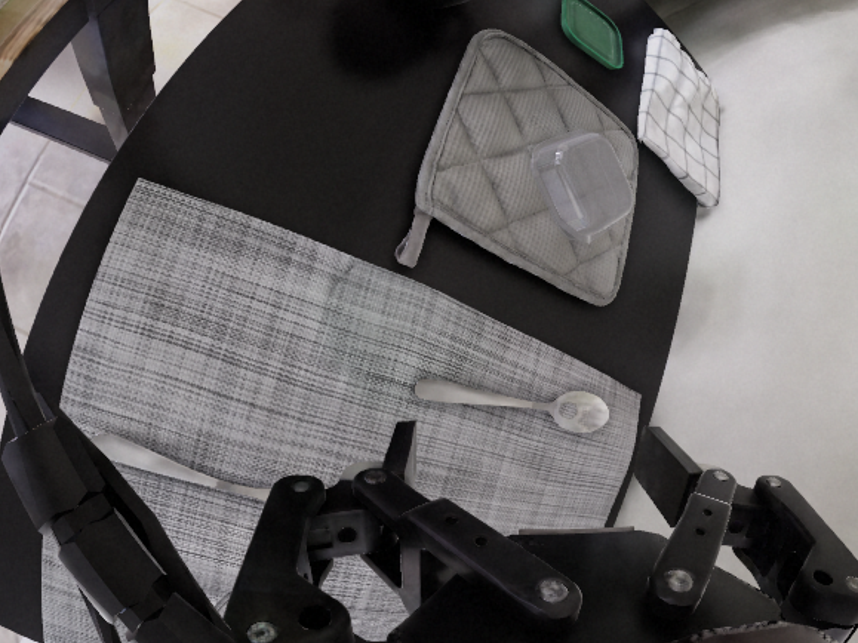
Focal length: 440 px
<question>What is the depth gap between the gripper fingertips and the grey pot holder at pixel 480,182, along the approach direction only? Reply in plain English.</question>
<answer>16.3 cm ahead.</answer>
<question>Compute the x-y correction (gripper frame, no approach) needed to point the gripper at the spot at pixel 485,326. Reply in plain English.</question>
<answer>It's 0.5 cm left and 1.1 cm up in the gripper's frame.</answer>
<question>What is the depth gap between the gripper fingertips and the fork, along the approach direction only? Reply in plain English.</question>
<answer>2.0 cm ahead.</answer>
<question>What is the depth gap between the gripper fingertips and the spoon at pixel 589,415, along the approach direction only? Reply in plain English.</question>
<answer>17.5 cm ahead.</answer>
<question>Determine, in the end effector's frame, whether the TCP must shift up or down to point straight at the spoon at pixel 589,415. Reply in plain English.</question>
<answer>It's down in the gripper's frame.</answer>
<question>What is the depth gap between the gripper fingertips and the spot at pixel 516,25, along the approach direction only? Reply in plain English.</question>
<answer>24.4 cm ahead.</answer>
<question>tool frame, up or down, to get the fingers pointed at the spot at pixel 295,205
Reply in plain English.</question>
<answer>In the gripper's own frame, pointing straight at the spot at pixel 295,205 requires the gripper to move up.</answer>
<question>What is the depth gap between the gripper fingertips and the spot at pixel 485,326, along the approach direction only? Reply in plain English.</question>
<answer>15.1 cm ahead.</answer>
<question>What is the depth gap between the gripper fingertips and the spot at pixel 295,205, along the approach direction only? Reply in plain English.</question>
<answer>10.6 cm ahead.</answer>
